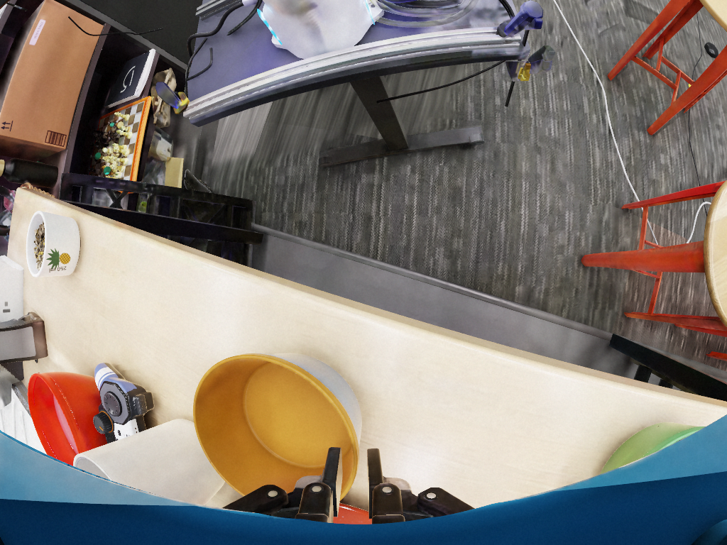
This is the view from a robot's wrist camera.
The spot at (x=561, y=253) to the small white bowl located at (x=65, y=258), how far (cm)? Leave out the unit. 130.0
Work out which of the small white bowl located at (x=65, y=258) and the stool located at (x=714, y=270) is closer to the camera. small white bowl
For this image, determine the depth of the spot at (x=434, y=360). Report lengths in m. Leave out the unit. 0.221
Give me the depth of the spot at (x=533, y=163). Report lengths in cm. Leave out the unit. 107.5
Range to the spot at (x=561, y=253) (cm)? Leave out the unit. 105.5
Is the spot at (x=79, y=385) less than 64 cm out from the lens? Yep
